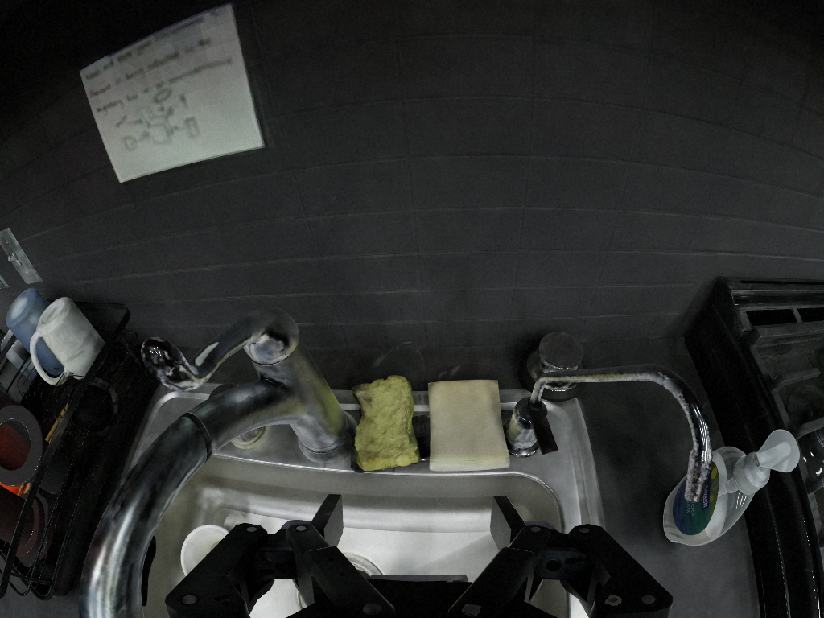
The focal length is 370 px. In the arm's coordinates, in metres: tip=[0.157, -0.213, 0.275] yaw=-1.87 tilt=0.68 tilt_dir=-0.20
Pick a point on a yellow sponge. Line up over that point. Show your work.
Yellow sponge: at (393, 422)
Going straight down, the gripper lands at: (433, 558)
Gap right in the image: about -0.032 m
Gap up in the image: about 0.122 m
Image right, in the arm's axes = (cos(yaw), sin(yaw)) = (cos(-1.87), sin(-1.87)) = (-0.295, -0.956)
Image up, in the arm's axes = (-sin(yaw), cos(yaw)) = (0.956, -0.295)
Move = gap right * image right + gap up * image up = -0.032 * (-0.295, -0.956) + 0.122 * (0.956, -0.295) = (0.126, -0.005) m
New position = tip + move = (0.157, -0.213) + (0.126, -0.005) = (0.283, -0.218) m
Distance to move = sqrt(0.126^2 + (-0.005)^2) = 0.126 m
Lined up before moving (within 0.02 m)? 0.126 >= 0.02, so no
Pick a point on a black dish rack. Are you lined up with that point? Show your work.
Black dish rack: at (55, 441)
Going straight down, the gripper lands at: (433, 558)
Gap right in the image: about -0.374 m
Gap up in the image: about 0.021 m
Image right, in the arm's axes = (cos(yaw), sin(yaw)) = (cos(-1.87), sin(-1.87)) = (-0.295, -0.956)
Image up, in the arm's axes = (-sin(yaw), cos(yaw)) = (0.956, -0.295)
Move = gap right * image right + gap up * image up = -0.374 * (-0.295, -0.956) + 0.021 * (0.956, -0.295) = (0.130, 0.351) m
New position = tip + move = (0.157, -0.213) + (0.130, 0.351) = (0.287, 0.138) m
Distance to move = sqrt(0.130^2 + 0.351^2) = 0.374 m
Lined up (within 0.02 m)? 0.374 >= 0.02, so no
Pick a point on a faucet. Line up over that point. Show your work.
Faucet: at (282, 335)
Going straight down, the gripper lands at: (433, 558)
Gap right in the image: about -0.090 m
Gap up in the image: about 0.108 m
Image right, in the arm's axes = (cos(yaw), sin(yaw)) = (cos(-1.87), sin(-1.87)) = (-0.295, -0.956)
Image up, in the arm's axes = (-sin(yaw), cos(yaw)) = (0.956, -0.295)
Move = gap right * image right + gap up * image up = -0.090 * (-0.295, -0.956) + 0.108 * (0.956, -0.295) = (0.130, 0.054) m
New position = tip + move = (0.157, -0.213) + (0.130, 0.054) = (0.287, -0.159) m
Distance to move = sqrt(0.130^2 + 0.054^2) = 0.141 m
Lined up before moving (within 0.02 m)? 0.141 >= 0.02, so no
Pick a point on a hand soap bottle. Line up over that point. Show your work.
Hand soap bottle: at (706, 520)
Going straight down, the gripper lands at: (433, 558)
Gap right in the image: about 0.231 m
Gap up in the image: about -0.029 m, ignoring height (the point only appears above the landing spot because of the viewpoint)
Image right, in the arm's axes = (cos(yaw), sin(yaw)) = (cos(-1.87), sin(-1.87)) = (-0.295, -0.956)
Image up, in the arm's axes = (-sin(yaw), cos(yaw)) = (0.956, -0.295)
Move = gap right * image right + gap up * image up = 0.231 * (-0.295, -0.956) + (-0.029) * (0.956, -0.295) = (-0.096, -0.212) m
New position = tip + move = (0.157, -0.213) + (-0.096, -0.212) = (0.061, -0.425) m
Distance to move = sqrt((-0.096)^2 + (-0.212)^2) = 0.233 m
Lined up before moving (within 0.02 m)? 0.233 >= 0.02, so no
